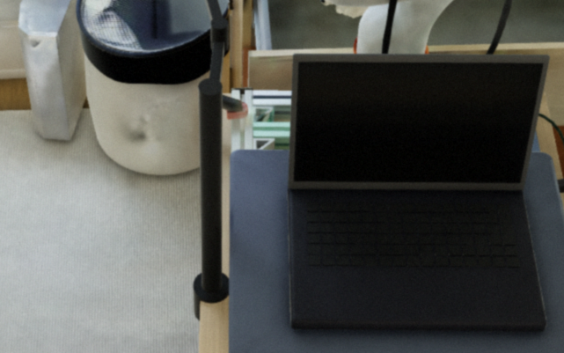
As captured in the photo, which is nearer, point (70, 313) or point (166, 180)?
point (70, 313)

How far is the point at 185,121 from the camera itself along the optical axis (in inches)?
118.18

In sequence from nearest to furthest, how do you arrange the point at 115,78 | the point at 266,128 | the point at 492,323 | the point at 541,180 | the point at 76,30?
1. the point at 492,323
2. the point at 541,180
3. the point at 266,128
4. the point at 115,78
5. the point at 76,30

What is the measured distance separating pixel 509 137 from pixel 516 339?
0.292 meters

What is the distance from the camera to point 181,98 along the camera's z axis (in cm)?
293.7

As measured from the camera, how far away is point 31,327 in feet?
9.407

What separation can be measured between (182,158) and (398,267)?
134.9cm

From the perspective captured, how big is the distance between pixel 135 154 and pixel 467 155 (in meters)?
1.356

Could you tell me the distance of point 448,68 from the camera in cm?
179.9

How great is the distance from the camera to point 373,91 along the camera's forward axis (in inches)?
71.74

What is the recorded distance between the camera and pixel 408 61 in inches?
70.49

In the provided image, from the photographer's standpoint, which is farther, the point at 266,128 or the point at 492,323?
the point at 266,128

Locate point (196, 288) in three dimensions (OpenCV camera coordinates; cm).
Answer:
(-13.5, 17.7, 205.0)

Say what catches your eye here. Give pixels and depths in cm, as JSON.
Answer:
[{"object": "laptop computer", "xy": [389, 251], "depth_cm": 186.0}]

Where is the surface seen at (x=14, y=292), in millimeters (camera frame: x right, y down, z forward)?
(-609, 264, 2929)

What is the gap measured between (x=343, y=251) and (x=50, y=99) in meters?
1.455

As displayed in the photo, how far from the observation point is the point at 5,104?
10.901 feet

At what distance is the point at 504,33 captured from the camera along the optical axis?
107.87 inches
